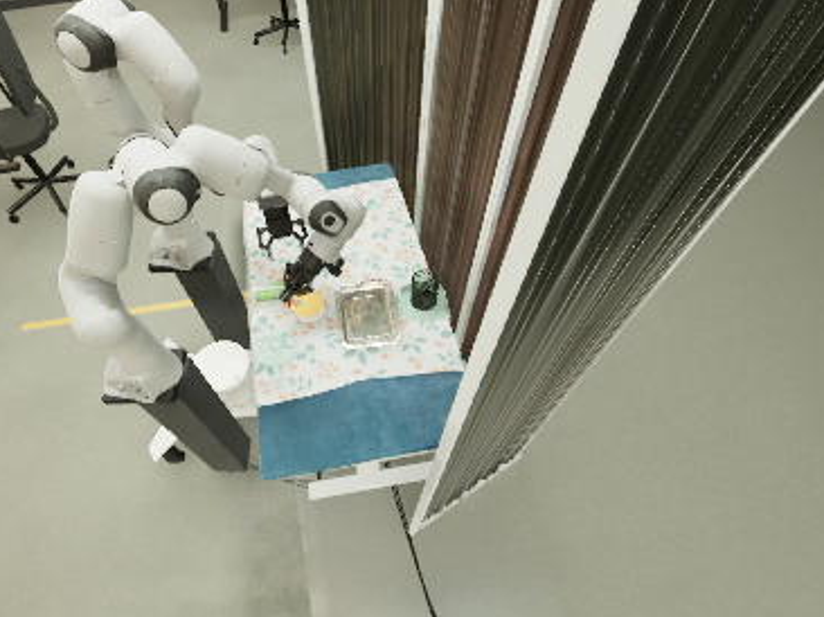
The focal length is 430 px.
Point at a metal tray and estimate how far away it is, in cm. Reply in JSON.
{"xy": [365, 323], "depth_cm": 131.9}
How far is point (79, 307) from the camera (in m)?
0.888
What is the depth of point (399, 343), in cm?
127.5
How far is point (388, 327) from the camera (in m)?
1.305
